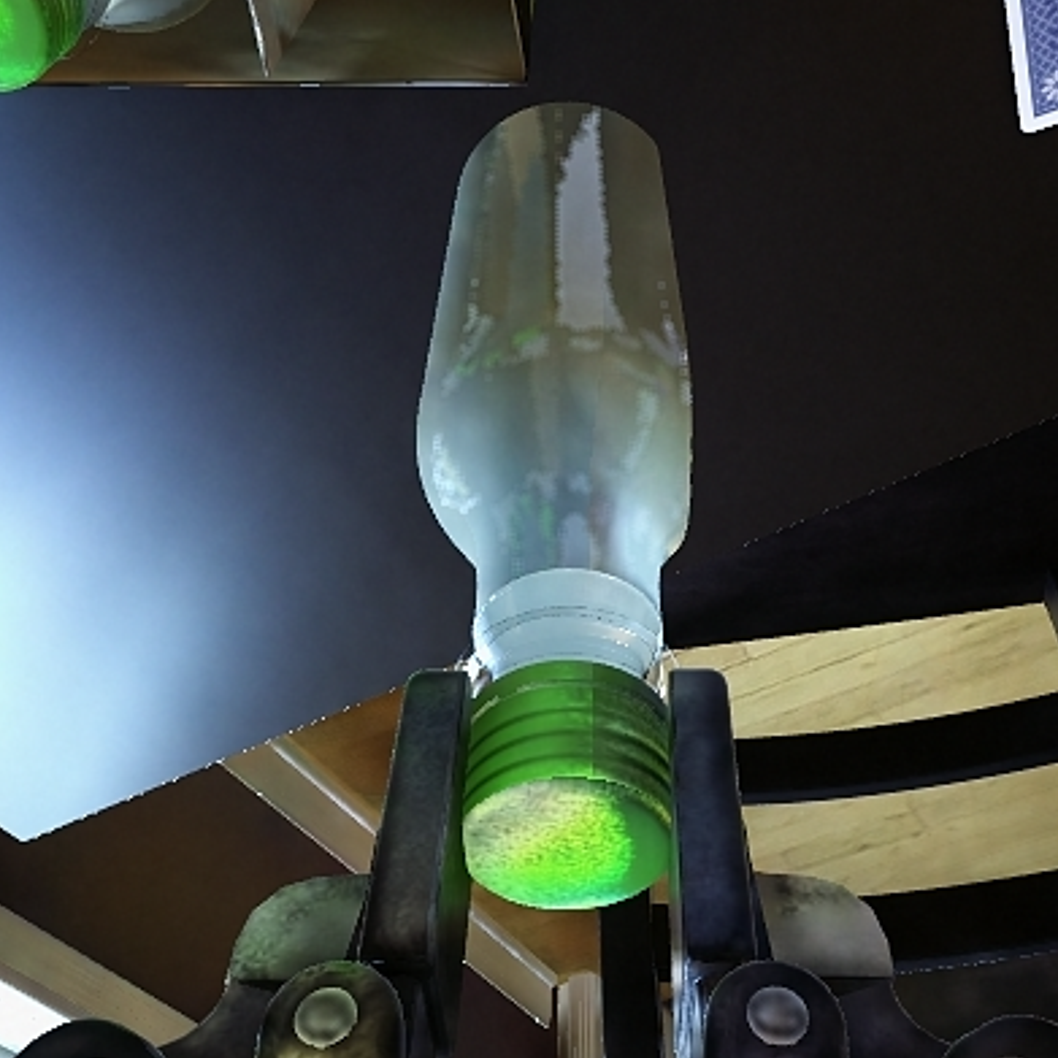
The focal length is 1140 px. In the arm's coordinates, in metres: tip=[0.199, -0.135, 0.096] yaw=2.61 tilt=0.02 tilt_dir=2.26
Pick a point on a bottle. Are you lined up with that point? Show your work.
Bottle: at (569, 477)
Where the gripper would land: (571, 616)
Gap right in the image ≈ 0.000 m
Gap up in the image ≈ 0.012 m
Image right, in the arm's axes = (cos(yaw), sin(yaw)) = (cos(2.61), sin(2.61)) = (-0.862, 0.507)
Image up, in the arm's axes = (-sin(yaw), cos(yaw)) = (-0.507, -0.862)
Move = gap right × image right + gap up × image up = 0.000 × (-0.862, 0.507) + 0.012 × (-0.507, -0.862) = (-0.006, -0.010) m
Goal = tip + move = (0.199, -0.135) + (-0.006, -0.010) = (0.193, -0.145) m
Length of the move = √((-0.006)² + (-0.010)²) = 0.012 m
Lined up (within 0.02 m)? 0.012 < 0.02, so yes
